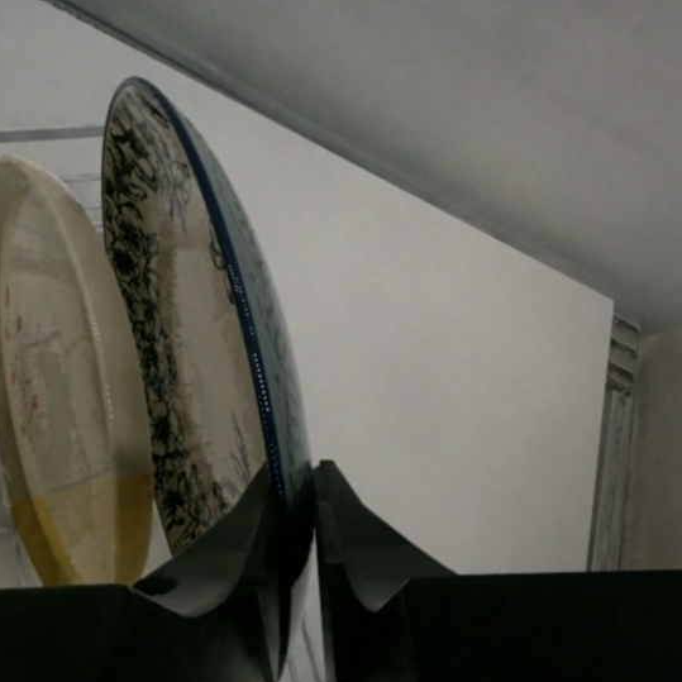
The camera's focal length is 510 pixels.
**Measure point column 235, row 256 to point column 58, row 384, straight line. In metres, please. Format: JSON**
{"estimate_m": 0.149}

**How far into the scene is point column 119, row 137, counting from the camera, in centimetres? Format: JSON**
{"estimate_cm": 20.2}

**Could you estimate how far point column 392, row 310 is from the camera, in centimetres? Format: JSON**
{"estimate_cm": 48.9}

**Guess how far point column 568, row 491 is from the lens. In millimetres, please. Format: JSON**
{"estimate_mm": 524}

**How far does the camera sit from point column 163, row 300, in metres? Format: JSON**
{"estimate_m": 0.246}

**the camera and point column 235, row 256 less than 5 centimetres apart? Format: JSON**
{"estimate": false}

